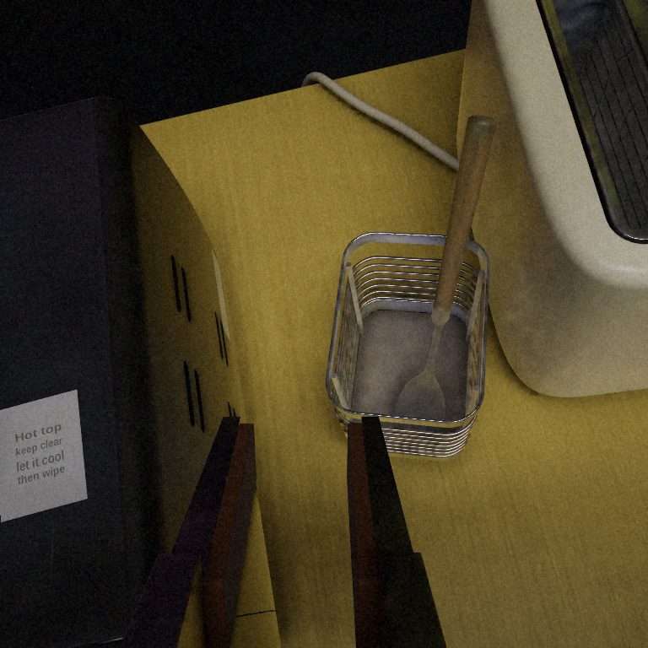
the surface at 164,149 farther than the wooden handled utensil at 410,402 by ... 13.3 centimetres
estimated depth of the wire utensil basket at 395,359 ... 41.1 centimetres
more remote of the surface at 457,249 and the surface at 579,179 ... the surface at 457,249
the surface at 558,566 depth (from camera) ... 36.2 centimetres
